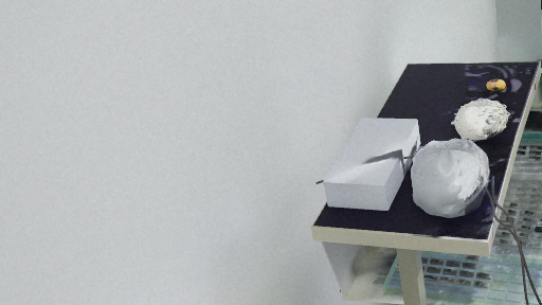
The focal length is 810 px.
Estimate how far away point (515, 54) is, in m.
3.450
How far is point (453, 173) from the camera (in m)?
1.532
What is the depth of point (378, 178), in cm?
159.7
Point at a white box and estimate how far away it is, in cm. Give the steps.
Pixel: (379, 181)
Endpoints: (343, 148), (404, 177)
Size in pixels = √((404 − 343)² + (177 − 148)²) = 68 px
Actual size ≈ 14.2 cm
Depth = focal length × actual size / size in pixels = 810 × 14.2 / 68 = 169.1 cm
